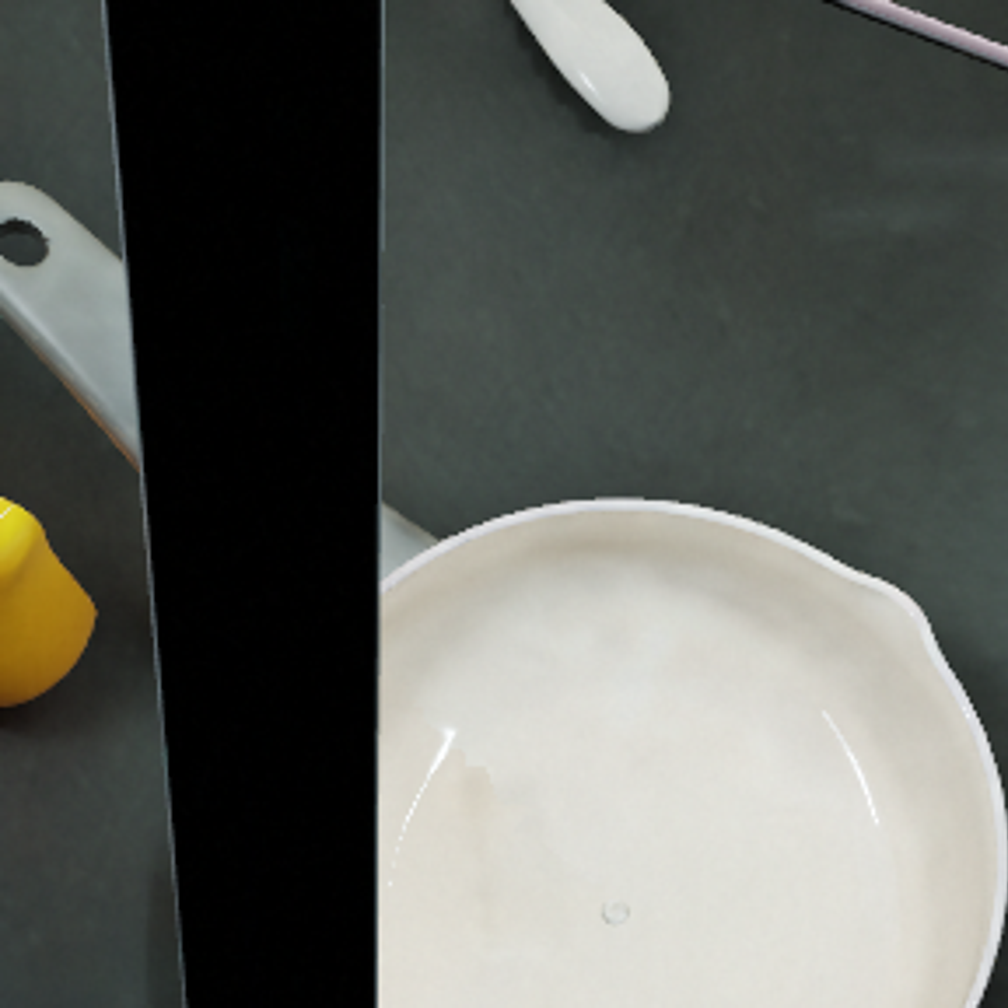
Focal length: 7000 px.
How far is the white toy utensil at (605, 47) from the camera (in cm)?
113.8
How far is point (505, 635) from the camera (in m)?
1.104
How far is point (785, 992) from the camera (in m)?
1.091
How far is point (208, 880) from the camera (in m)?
0.680
